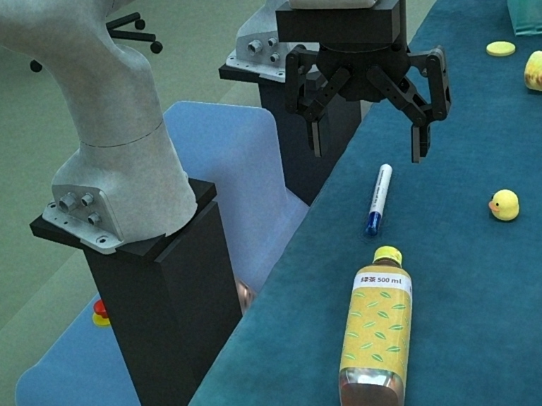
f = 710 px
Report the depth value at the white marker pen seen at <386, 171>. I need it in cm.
97.9

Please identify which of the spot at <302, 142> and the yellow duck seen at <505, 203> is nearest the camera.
yellow duck seen at <505, 203>

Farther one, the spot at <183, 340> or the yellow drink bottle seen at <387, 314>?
spot at <183, 340>

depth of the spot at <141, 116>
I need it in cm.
85.7

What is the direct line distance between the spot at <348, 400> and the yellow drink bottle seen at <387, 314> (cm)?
9.5

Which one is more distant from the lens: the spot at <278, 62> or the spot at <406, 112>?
spot at <278, 62>

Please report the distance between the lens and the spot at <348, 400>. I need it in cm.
65.6

